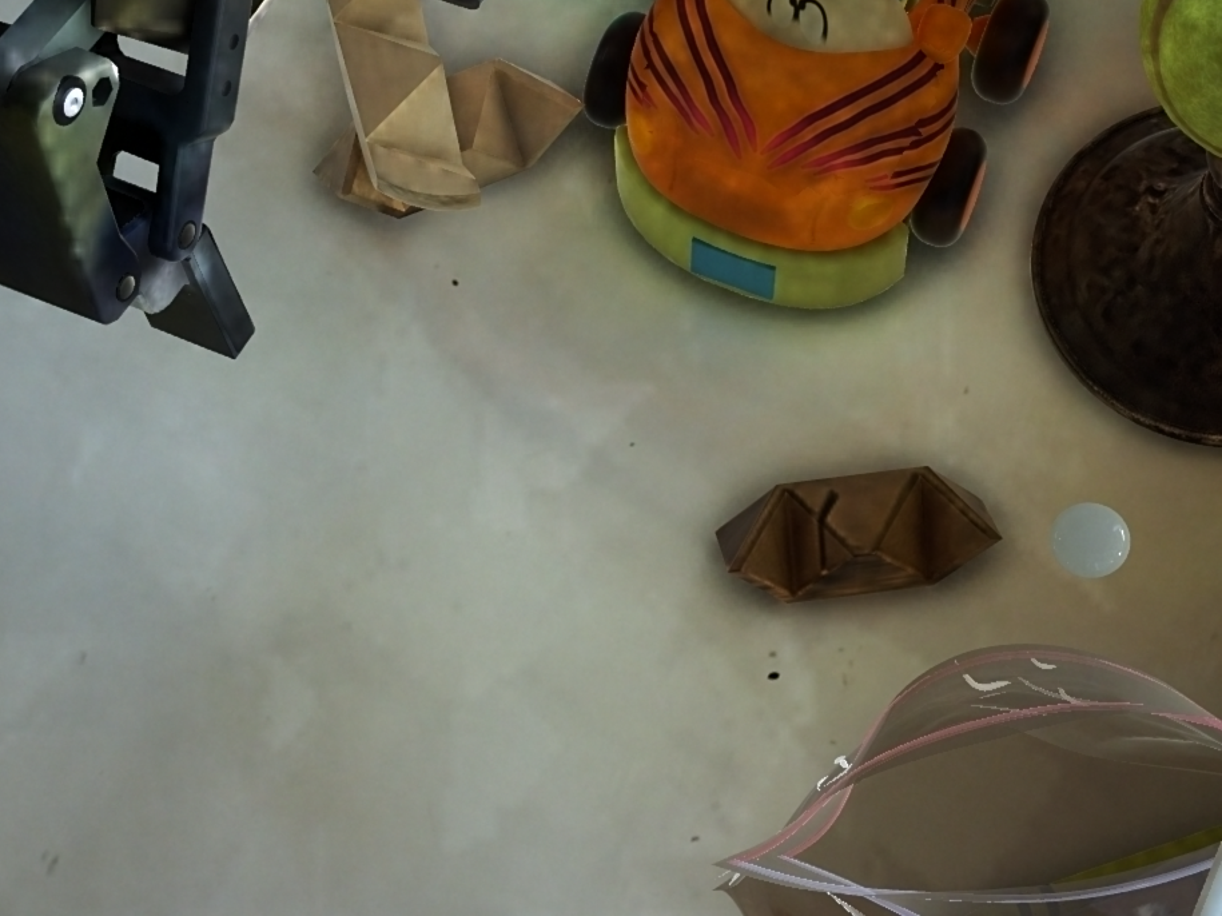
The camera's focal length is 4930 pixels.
- How wide do my fingers need to spread to hold the glass drop? Round it. Tell me briefly.
- Somewhere near 2 cm.
- Tell me how far into the scene the tan faceted toy at pixel [421, 156] sits, measured from the camera. Round it. Tell me briefly.
- Close to 117 cm.
- Please tell me the depth of the glass drop as seen from the camera. Round it. Tell me briefly.
- 116 cm from the camera.
